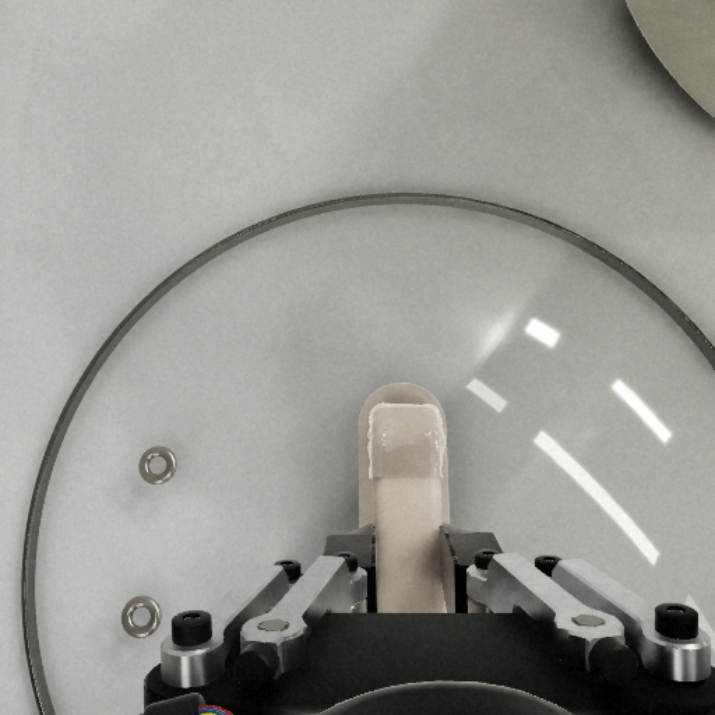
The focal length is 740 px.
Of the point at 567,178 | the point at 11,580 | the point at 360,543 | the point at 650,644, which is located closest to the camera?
the point at 650,644

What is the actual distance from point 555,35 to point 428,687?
1.023 feet

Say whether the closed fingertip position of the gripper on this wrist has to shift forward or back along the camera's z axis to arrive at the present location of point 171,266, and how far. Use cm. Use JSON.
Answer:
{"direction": "forward", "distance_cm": 7.5}

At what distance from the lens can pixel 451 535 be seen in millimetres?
196

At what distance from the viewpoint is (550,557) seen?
6.38 inches

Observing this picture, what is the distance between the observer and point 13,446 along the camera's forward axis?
0.958 feet

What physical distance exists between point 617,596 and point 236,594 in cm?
6.9

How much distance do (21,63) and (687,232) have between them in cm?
30.2

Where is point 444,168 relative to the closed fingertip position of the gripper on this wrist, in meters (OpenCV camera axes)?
(0.022, -0.136, 0.081)

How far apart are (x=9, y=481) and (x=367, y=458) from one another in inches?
5.68

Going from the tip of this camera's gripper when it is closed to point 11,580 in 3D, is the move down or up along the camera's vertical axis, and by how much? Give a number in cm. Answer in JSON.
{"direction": "down", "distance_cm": 2.9}

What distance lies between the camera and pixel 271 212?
1.026ft

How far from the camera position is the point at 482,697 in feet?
0.287

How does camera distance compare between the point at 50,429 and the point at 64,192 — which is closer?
the point at 50,429

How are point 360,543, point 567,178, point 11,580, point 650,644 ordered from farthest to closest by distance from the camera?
point 567,178 → point 11,580 → point 360,543 → point 650,644

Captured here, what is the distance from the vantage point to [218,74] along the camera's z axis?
0.331 m

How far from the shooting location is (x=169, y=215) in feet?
1.031

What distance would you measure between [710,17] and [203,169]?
0.208 m

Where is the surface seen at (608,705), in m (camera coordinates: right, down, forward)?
(0.037, 0.051, 0.108)

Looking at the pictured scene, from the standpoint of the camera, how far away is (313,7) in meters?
0.338

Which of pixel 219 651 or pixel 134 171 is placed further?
pixel 134 171

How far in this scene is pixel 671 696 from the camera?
11.1 cm

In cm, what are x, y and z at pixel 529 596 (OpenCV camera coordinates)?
(3.2, 4.4, 13.7)

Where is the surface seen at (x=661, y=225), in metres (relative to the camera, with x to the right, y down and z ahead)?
(0.125, -0.054, 0.305)

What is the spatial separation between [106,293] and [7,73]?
0.120 m

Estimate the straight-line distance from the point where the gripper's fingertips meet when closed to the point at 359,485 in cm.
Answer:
2.9

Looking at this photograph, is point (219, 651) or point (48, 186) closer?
point (219, 651)
